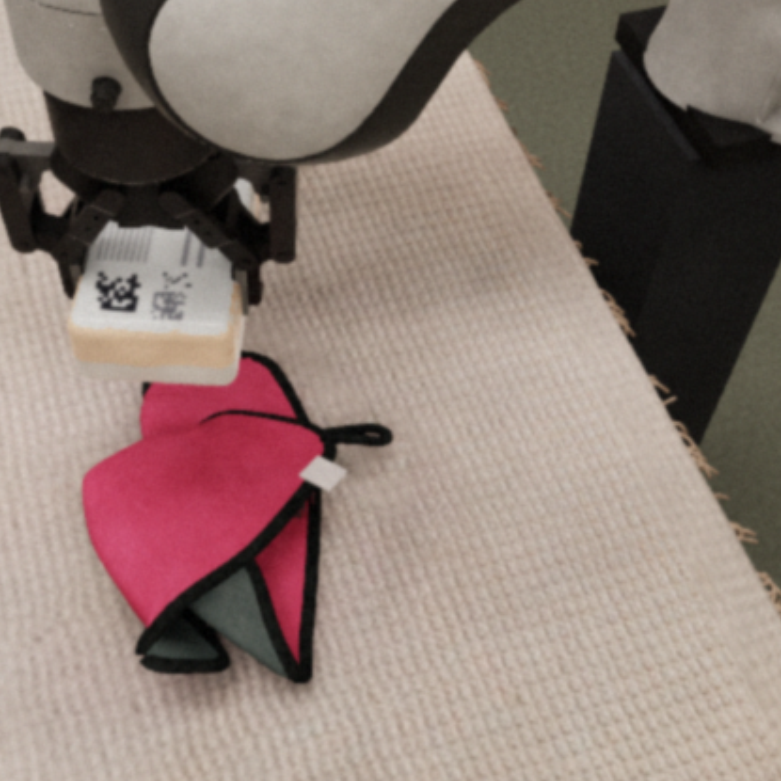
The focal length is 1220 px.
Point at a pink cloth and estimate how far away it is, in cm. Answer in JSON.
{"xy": [249, 541], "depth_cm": 67.2}
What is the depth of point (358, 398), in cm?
78.0
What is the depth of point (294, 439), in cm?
72.2
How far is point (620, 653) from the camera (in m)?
0.68
